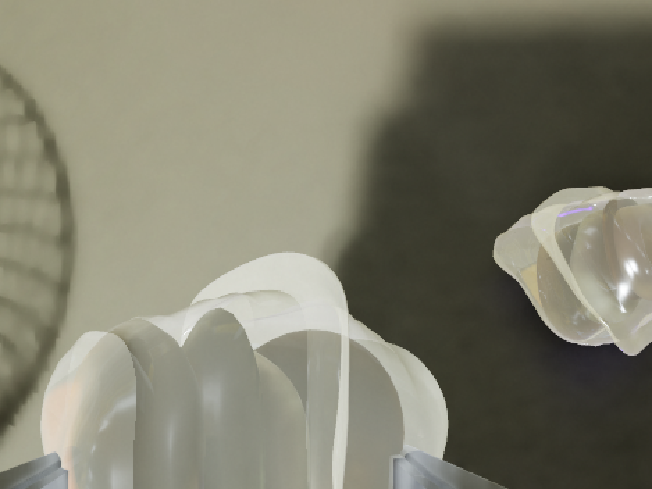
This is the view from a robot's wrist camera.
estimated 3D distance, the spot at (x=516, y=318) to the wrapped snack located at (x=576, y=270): 3 centimeters
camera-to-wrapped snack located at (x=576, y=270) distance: 21 centimeters
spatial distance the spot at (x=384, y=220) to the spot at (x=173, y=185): 6 centimeters
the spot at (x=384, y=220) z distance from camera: 25 centimeters
